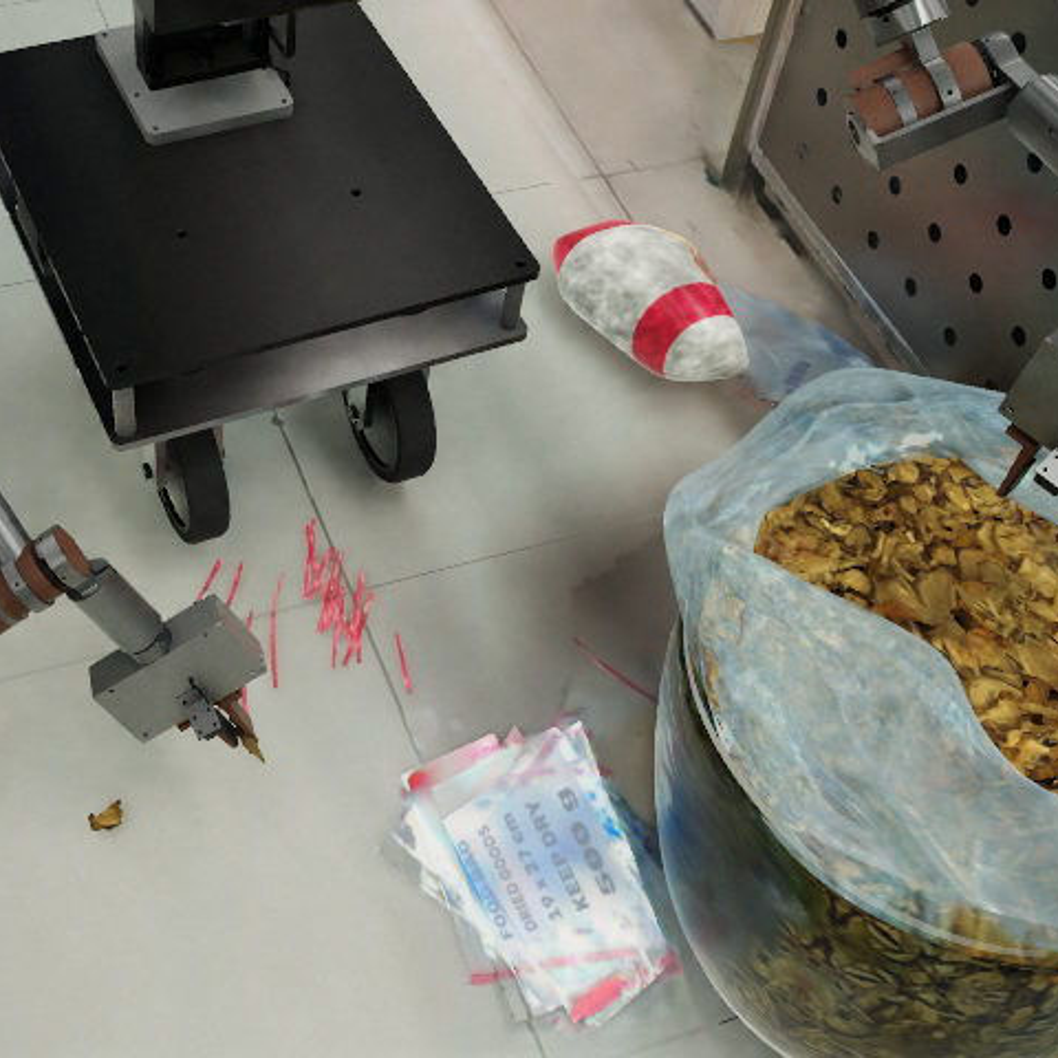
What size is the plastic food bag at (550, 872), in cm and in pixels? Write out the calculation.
Real size ≈ 25.2 cm
Edges: (493, 760), (602, 973)
Apparent size = √((602 - 493)² + (973 - 760)²) = 239 px
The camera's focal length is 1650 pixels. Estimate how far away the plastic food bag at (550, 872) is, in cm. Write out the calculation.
Distance from the camera = focal length · real size / apparent size = 1650 · 25.2 / 239 = 174.0 cm
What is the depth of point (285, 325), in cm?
162.4
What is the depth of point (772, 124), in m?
2.244
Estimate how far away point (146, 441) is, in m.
1.642
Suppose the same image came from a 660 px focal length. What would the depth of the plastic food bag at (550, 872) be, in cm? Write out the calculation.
Distance from the camera = focal length · real size / apparent size = 660 · 25.2 / 239 = 69.6 cm
